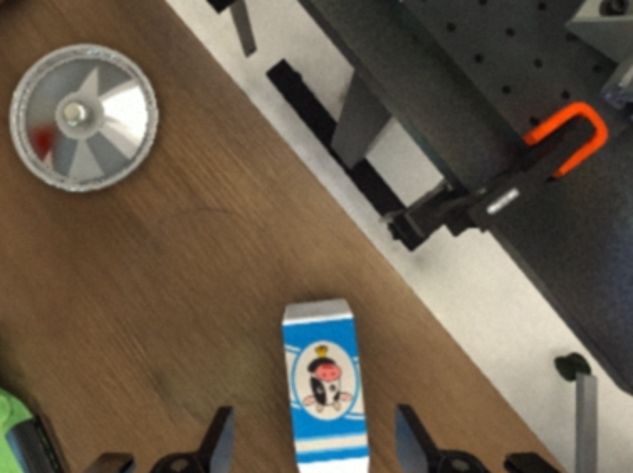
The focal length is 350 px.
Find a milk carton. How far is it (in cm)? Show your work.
Position in the image: (313, 408)
Edges: (290, 400), (362, 392)
Apparent size = √((362 − 290)² + (400 − 392)²) = 72 px
Real size ≈ 3.8 cm
Distance from the camera = focal length × real size ÷ apparent size = 350 × 3.8 ÷ 72 = 18.5 cm
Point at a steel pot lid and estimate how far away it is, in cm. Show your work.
Position in the image: (84, 98)
Edges: (10, 117), (157, 117)
Apparent size = 157 − 10 = 147 px
Real size ≈ 9.7 cm
Distance from the camera = focal length × real size ÷ apparent size = 350 × 9.7 ÷ 147 = 23.1 cm
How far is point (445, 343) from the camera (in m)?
0.23
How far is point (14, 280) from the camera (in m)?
0.23
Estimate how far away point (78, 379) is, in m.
0.23
